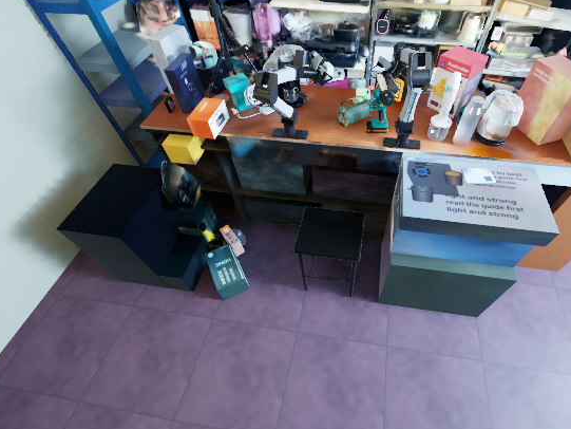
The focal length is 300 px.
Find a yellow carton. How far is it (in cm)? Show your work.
Location: (188, 146)
Opposite edges: (181, 163), (184, 135)
Size in pixels = sqrt((184 - 181)^2 + (163 - 135)^2) = 28 px
Physical size ≈ 16.9 cm
Depth = focal length * physical size / size in pixels = 300 * 16.9 / 28 = 181.1 cm
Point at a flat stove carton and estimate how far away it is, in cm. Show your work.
Location: (445, 207)
Opposite edges: (399, 191), (549, 208)
Size in pixels = sqrt((549 - 399)^2 + (208 - 191)^2) = 151 px
Physical size ≈ 69.7 cm
Depth = focal length * physical size / size in pixels = 300 * 69.7 / 151 = 138.5 cm
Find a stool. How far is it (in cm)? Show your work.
Location: (321, 240)
Opposite edges: (294, 245), (360, 255)
Size in pixels = sqrt((360 - 294)^2 + (255 - 245)^2) = 67 px
Physical size ≈ 39.1 cm
Depth = focal length * physical size / size in pixels = 300 * 39.1 / 67 = 175.1 cm
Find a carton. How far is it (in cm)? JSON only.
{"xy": [549, 111], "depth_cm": 148.4}
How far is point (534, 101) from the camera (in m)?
1.547
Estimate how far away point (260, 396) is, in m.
1.773
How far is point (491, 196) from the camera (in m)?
1.435
